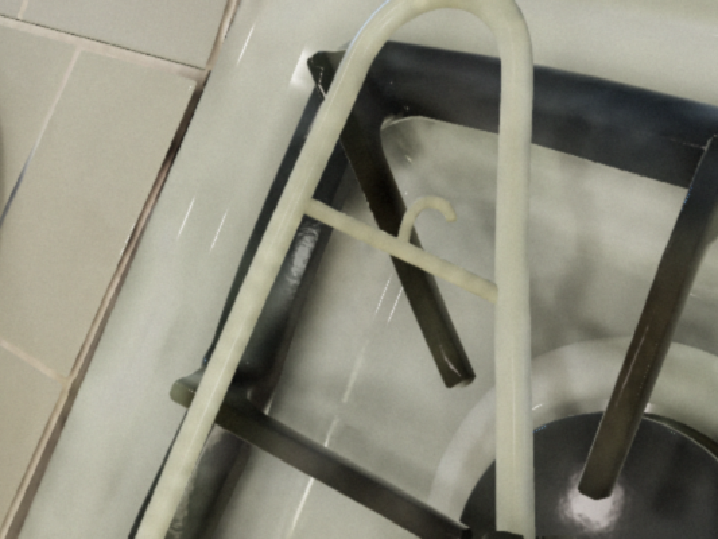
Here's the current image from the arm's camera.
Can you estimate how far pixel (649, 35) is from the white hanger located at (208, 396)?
~145 mm
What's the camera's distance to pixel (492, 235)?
~281 mm
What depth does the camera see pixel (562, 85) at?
~243 mm
